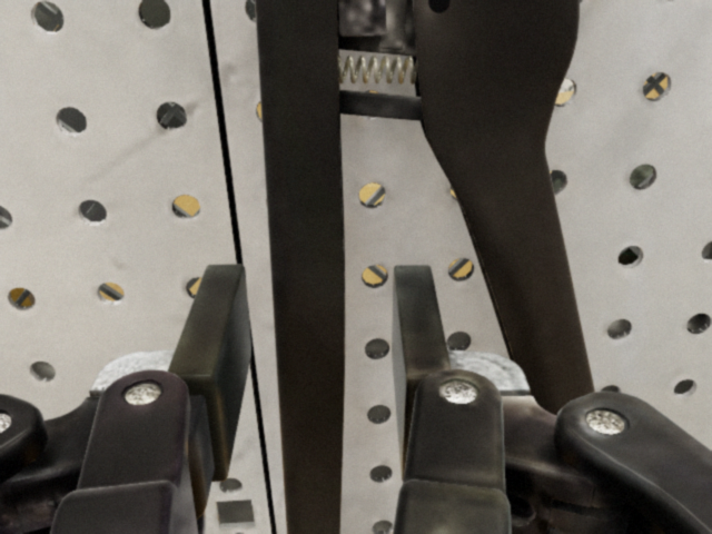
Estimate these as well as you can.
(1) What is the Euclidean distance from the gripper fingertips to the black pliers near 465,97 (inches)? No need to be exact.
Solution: approx. 2 in
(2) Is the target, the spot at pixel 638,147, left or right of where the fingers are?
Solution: right
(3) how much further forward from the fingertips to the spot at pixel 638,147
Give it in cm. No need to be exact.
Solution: approx. 7 cm
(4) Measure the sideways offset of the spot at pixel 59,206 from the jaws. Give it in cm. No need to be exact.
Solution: 7 cm left
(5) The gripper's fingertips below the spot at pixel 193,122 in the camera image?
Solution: yes
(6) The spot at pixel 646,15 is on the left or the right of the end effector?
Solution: right
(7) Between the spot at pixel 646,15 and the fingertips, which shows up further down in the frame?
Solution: the fingertips
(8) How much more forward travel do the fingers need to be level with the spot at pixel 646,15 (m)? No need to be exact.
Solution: approx. 0.07 m
